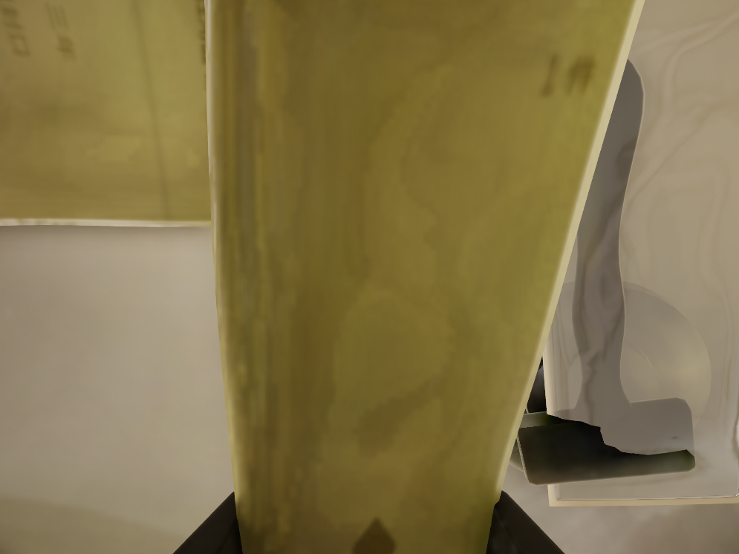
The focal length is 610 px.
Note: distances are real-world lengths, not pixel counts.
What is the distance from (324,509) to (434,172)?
0.052 m

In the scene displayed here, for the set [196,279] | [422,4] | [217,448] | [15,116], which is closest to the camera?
[422,4]

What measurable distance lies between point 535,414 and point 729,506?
60 millimetres

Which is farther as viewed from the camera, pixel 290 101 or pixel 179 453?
pixel 179 453

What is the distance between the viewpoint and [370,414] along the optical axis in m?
0.077

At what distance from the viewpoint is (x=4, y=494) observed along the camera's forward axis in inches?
6.22

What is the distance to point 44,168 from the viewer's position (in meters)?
0.121

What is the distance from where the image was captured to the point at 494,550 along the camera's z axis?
98 mm

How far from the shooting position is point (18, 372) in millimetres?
149

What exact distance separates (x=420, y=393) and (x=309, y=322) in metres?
0.018

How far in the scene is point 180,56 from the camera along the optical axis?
11.2 centimetres

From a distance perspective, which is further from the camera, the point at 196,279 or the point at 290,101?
the point at 196,279

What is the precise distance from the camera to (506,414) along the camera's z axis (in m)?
0.082

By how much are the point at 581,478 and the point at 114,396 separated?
0.404 feet

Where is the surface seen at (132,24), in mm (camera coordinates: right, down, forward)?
(-41, -44, 107)

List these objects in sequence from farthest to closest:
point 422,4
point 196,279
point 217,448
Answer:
point 217,448 → point 196,279 → point 422,4

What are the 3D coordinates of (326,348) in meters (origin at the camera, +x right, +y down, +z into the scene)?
(-0.005, 0.008, 0.070)

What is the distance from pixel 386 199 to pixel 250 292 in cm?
1.8

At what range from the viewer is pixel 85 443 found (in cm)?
16.2

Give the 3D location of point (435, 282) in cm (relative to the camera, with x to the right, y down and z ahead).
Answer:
(0.7, 0.1, 6.8)

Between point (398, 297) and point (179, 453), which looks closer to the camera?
point (398, 297)

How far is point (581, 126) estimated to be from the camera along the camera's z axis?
6.4 centimetres

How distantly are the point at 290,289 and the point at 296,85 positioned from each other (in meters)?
0.021
